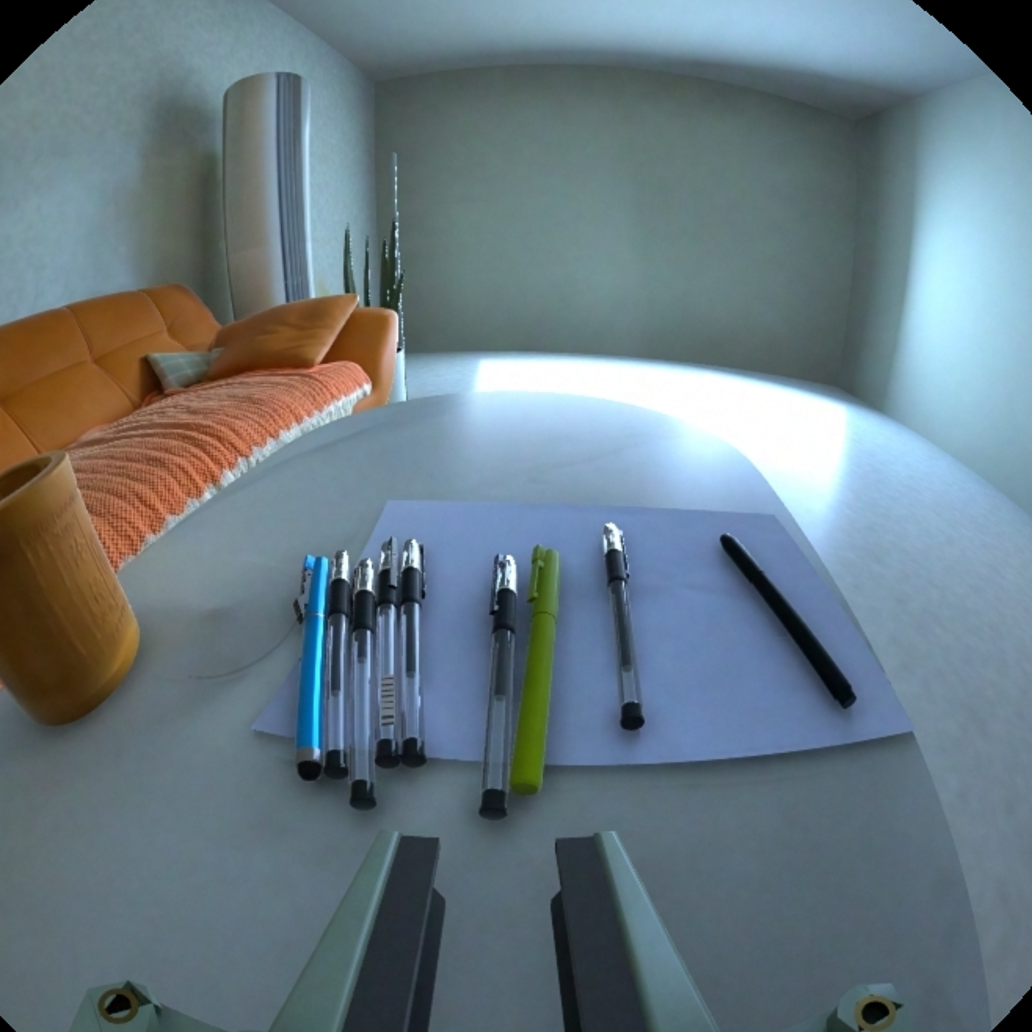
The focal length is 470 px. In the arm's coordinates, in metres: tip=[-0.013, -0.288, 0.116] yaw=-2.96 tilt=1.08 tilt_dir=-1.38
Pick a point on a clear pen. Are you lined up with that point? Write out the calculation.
Clear pen: pixel (408, 734)
Going straight down, the gripper lands at: (501, 932)
Gap right in the picture ~ -0.034 m
Gap up in the picture ~ 0.069 m
Picture right, in the arm's axes = (cos(yaw), sin(yaw)) = (cos(-2.96), sin(-2.96)) = (-0.984, -0.181)
Picture up, in the arm's axes = (-sin(yaw), cos(yaw)) = (0.181, -0.984)
Move = gap right * picture right + gap up * picture up = -0.034 * (-0.984, -0.181) + 0.069 * (0.181, -0.984) = (0.046, -0.062) m
Target = tip + move = (-0.013, -0.288) + (0.046, -0.062) = (0.033, -0.350) m
Length of the move = sqrt(0.046**2 + (-0.062)**2) = 0.077 m
Lined up (within 0.02 m)? 0.077 >= 0.02, so no
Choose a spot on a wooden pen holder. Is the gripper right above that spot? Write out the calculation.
Wooden pen holder: pixel (36, 606)
Going straight down, the gripper lands at: (501, 932)
Gap right in the picture ~ -0.203 m
Gap up in the picture ~ 0.069 m
Picture right, in the arm's axes = (cos(yaw), sin(yaw)) = (cos(-2.96), sin(-2.96)) = (-0.984, -0.181)
Picture up, in the arm's axes = (-sin(yaw), cos(yaw)) = (0.181, -0.984)
Move = gap right * picture right + gap up * picture up = -0.203 * (-0.984, -0.181) + 0.069 * (0.181, -0.984) = (0.212, -0.031) m
Target = tip + move = (-0.013, -0.288) + (0.212, -0.031) = (0.199, -0.319) m
Length of the move = sqrt(0.212**2 + (-0.031)**2) = 0.214 m
Lined up (within 0.02 m)? 0.214 >= 0.02, so no
